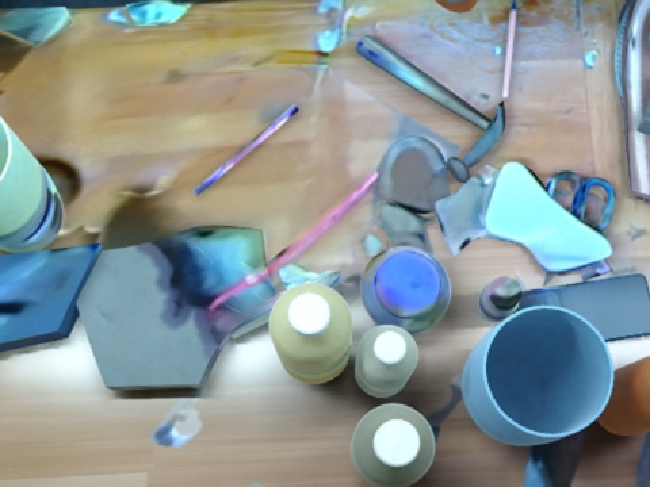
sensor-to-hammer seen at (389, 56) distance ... 125.3 centimeters.
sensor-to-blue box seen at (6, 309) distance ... 115.7 centimeters.
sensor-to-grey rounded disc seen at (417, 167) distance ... 124.3 centimeters.
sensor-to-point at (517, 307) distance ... 119.2 centimeters.
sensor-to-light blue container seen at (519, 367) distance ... 117.8 centimeters.
